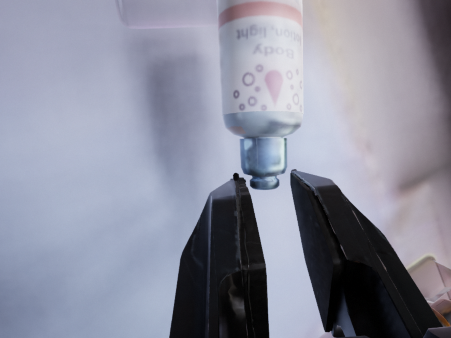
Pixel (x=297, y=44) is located 1.8 inches from the end effector's fingertips.
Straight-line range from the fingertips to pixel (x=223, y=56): 1.8 inches.
